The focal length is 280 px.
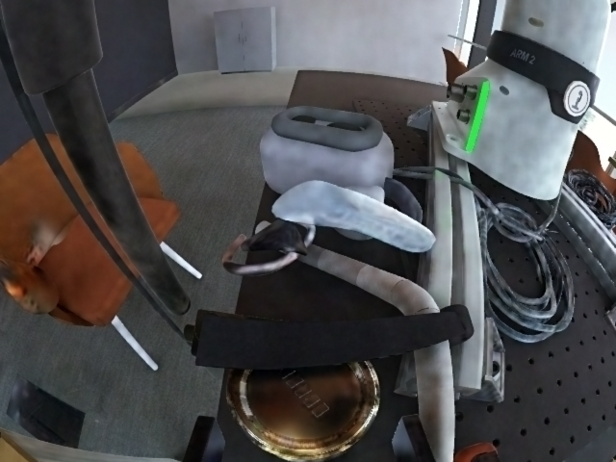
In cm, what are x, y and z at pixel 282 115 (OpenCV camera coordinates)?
(-2.4, -10.9, 24.4)

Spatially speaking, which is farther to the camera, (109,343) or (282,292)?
(109,343)

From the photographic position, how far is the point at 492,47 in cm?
18.8

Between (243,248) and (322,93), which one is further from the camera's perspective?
(322,93)

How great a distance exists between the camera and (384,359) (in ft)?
0.563

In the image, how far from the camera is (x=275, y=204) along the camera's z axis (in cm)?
19.7

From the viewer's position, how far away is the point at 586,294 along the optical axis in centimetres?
18.3

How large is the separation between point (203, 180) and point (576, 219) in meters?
1.856

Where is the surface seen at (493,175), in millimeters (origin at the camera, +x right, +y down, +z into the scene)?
(183, -55, 226)

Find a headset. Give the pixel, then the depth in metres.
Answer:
(322, 168), 0.232 metres

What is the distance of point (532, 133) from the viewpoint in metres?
0.182

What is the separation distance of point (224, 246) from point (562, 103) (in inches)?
53.62

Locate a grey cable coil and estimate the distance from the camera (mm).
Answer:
(501, 210), 226 mm

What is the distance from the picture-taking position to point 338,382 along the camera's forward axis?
0.094m

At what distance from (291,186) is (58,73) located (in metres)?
0.232

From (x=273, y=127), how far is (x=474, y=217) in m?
0.189

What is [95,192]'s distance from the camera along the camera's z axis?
64 millimetres

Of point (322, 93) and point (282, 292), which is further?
point (322, 93)

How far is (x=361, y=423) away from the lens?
8.1 cm
